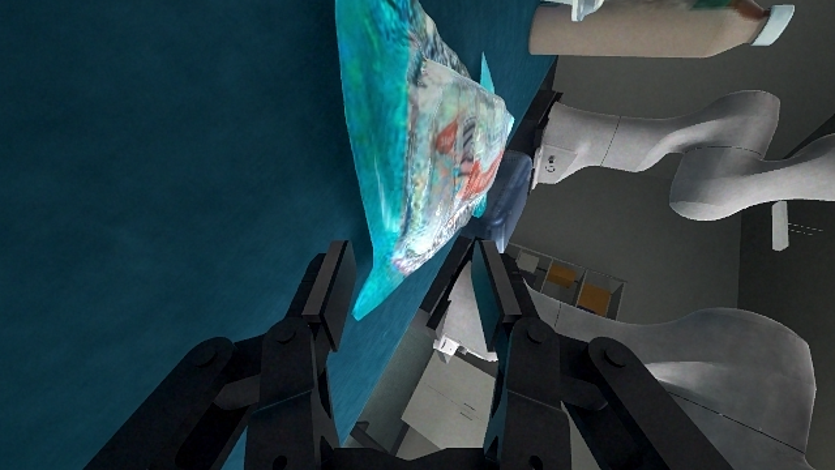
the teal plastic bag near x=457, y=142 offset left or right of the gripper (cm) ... right: 2.4
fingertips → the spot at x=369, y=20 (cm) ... 10.0
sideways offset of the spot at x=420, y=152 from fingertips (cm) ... right: 0.3
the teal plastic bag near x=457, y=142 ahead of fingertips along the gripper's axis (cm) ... 7.0
